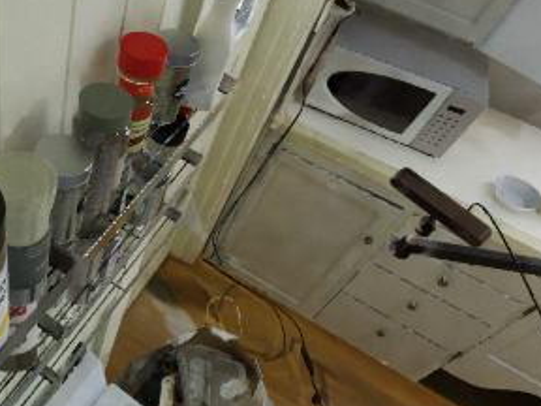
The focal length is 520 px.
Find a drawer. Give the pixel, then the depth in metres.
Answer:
[448, 324], 2.235 metres

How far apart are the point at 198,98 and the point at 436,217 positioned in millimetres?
607

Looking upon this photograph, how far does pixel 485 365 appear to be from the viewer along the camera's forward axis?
2303 millimetres

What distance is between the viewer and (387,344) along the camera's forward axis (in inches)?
95.50

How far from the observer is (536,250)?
1.90 metres

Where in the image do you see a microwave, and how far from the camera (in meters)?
(370, 81), 1.872 meters

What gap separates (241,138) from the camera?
189.6cm

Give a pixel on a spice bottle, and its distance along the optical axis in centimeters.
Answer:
(106, 128), 37.0 centimeters

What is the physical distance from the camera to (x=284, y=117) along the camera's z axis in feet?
6.26

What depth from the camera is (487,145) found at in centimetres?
218.7

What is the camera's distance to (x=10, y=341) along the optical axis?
332 millimetres

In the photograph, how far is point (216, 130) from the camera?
1896 mm

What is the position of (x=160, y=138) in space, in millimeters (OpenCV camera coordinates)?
(-128, -73, 582)

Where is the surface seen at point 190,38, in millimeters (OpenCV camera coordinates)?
(-81, -159, 506)
